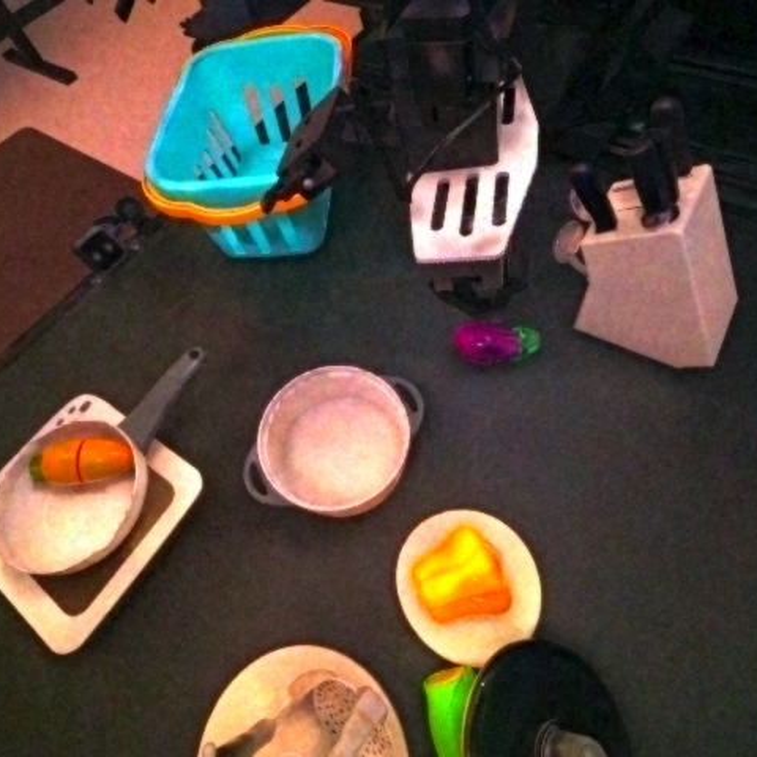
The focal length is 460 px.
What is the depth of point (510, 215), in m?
0.22
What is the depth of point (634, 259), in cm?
33.0
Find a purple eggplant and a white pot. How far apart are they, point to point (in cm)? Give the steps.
Purple eggplant: at (480, 349), depth ≈ 39.4 cm
White pot: at (354, 429), depth ≈ 40.6 cm
Gap in the image plane ≈ 12.8 cm
Depth gap = 40.6 - 39.4 = 1.2 cm
Total distance = sqrt(gap in the image plane^2 + depth gap^2) = sqrt(12.8^2 + 1.2^2) = 12.9 cm
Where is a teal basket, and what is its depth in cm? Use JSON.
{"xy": [164, 169], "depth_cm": 44.6}
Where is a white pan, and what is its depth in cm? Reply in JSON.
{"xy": [46, 536], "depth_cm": 36.6}
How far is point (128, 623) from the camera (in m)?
0.36
